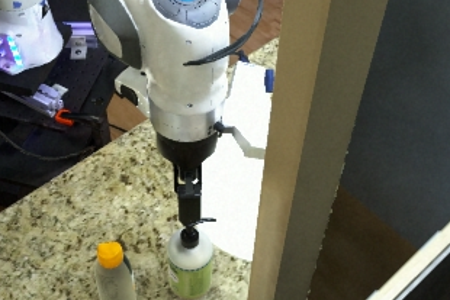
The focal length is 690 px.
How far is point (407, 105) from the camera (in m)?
0.49
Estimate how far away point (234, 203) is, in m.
1.34
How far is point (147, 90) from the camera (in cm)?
74.4
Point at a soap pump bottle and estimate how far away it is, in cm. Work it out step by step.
Pixel: (183, 264)
Opposite edges: (168, 263), (211, 263)
Apparent span = 211 − 168 = 43 px
Actual span ≈ 6.3 cm
Depth = focal length × actual span / apparent span = 690 × 6.3 / 43 = 101.1 cm
